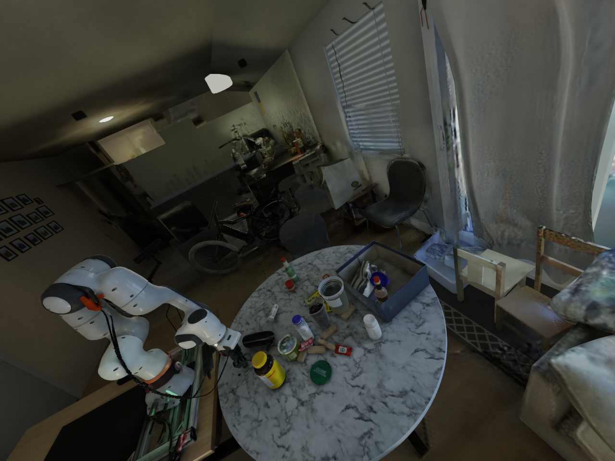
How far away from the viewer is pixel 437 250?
1.950 metres

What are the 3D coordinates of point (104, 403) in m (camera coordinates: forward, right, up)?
(1.182, -1.050, -0.896)

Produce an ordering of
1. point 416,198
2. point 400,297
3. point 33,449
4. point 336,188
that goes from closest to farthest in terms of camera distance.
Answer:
point 400,297 → point 33,449 → point 416,198 → point 336,188

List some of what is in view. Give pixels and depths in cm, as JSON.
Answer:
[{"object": "bag", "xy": [331, 174], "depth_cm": 237.8}, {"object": "bicycle", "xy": [212, 216], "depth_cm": 259.5}, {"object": "chair", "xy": [388, 215], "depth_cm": 204.5}, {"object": "green container", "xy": [291, 356], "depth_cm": 93.7}]

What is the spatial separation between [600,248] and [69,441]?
2547 millimetres

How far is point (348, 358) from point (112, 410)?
121.4 centimetres

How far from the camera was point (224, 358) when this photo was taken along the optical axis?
1106 millimetres

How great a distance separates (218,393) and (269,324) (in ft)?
1.122

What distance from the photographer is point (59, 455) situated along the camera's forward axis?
1.035 metres

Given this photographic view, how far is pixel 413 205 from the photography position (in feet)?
6.634

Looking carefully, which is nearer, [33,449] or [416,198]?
[33,449]

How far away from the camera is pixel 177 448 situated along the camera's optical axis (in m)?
0.816

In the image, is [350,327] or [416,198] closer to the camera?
[350,327]

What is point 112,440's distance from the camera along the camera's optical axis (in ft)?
3.266

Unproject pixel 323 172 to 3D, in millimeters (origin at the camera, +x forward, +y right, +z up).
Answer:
(2346, 165, 600)

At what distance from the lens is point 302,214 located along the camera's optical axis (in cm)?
200.4

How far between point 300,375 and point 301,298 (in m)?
0.389

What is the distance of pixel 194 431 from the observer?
0.889 metres
